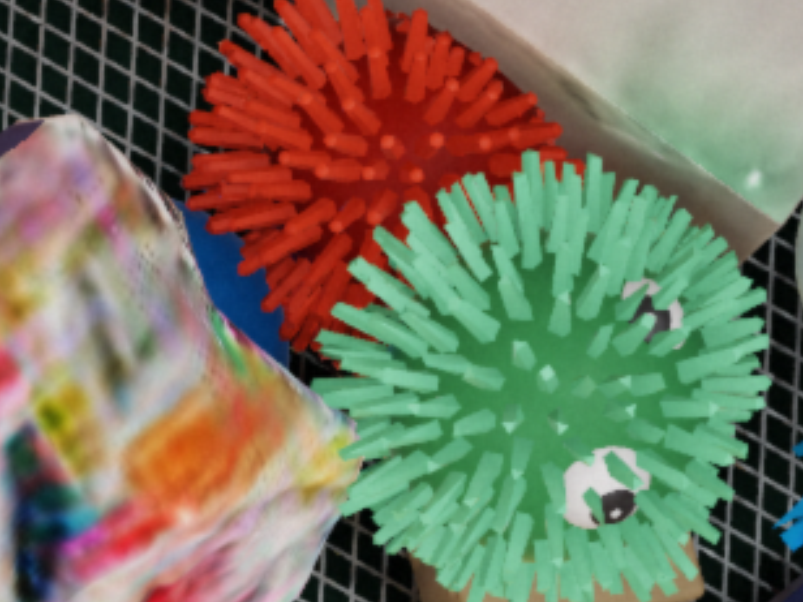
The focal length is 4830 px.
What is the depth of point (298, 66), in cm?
46.4
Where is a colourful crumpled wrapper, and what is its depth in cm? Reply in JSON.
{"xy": [3, 345], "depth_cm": 42.2}
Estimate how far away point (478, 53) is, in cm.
46.5
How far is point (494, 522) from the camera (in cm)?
43.6
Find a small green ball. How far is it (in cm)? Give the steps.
Pixel: (504, 449)
Endpoints: (452, 591), (628, 179)
Size in the image = sqrt((628 - 452)^2 + (591 - 179)^2) = 448 px
Physical size: about 4.1 cm
Depth = focal length * physical size / size in the image = 4830 * 4.1 / 448 = 44.2 cm
